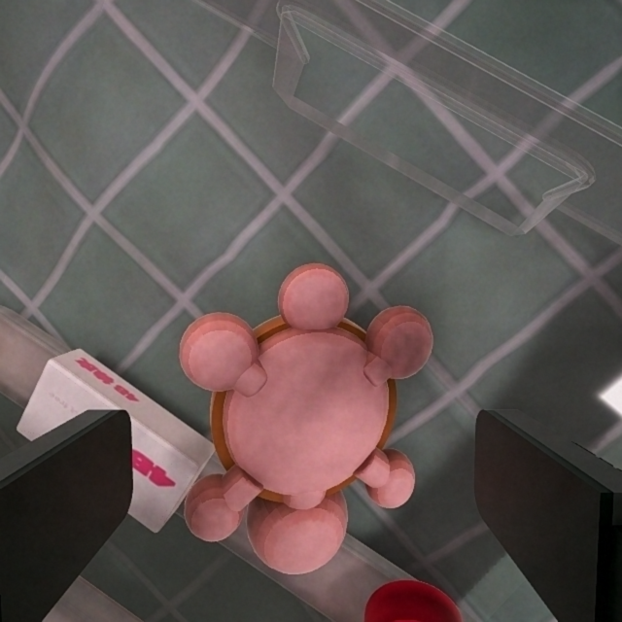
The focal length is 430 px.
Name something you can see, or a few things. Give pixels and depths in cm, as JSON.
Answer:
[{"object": "turtle toy", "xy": [297, 374], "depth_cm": 9.3}]

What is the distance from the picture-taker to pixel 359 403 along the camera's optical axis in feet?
0.323

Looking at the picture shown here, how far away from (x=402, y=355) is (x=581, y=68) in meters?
0.086

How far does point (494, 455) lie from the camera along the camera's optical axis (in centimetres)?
7.9

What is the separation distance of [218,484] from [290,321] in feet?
0.139

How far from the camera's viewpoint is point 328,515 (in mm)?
112

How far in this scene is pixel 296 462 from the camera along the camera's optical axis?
99 millimetres

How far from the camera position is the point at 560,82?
0.109m

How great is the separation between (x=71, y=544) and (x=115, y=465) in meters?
0.016

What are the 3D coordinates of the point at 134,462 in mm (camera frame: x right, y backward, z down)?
(-53, -129, 46)

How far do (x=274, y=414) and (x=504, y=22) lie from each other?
0.371ft

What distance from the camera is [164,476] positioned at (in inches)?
5.03

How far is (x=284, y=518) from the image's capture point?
10.9 cm

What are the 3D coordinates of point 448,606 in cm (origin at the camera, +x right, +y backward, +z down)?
(4.1, -12.6, 8.7)

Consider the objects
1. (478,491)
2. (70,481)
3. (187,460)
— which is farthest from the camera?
(187,460)

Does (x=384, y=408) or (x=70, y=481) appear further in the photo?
(x=384, y=408)

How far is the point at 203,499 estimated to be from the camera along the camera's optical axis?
0.098 metres

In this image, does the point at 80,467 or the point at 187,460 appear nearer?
the point at 80,467
